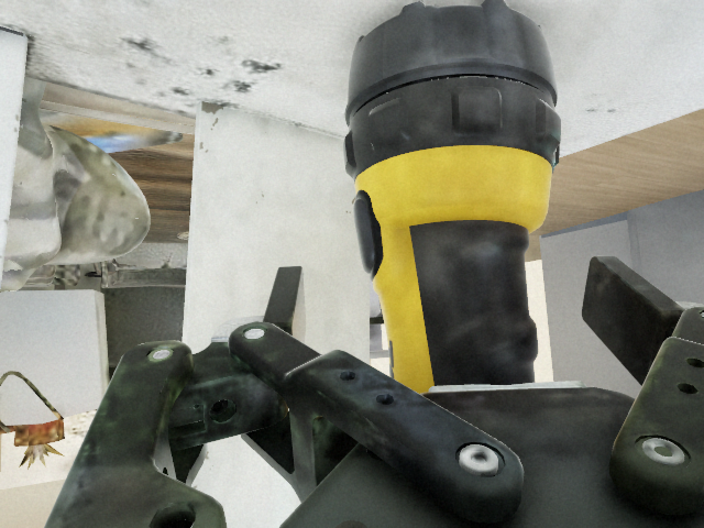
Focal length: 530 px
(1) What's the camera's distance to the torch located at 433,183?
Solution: 140 mm.
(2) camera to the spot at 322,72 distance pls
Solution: 186 mm.
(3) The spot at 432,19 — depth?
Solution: 145 mm.
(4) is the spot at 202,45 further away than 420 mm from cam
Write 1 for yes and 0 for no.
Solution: 0
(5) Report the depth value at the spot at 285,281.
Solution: 144 mm.
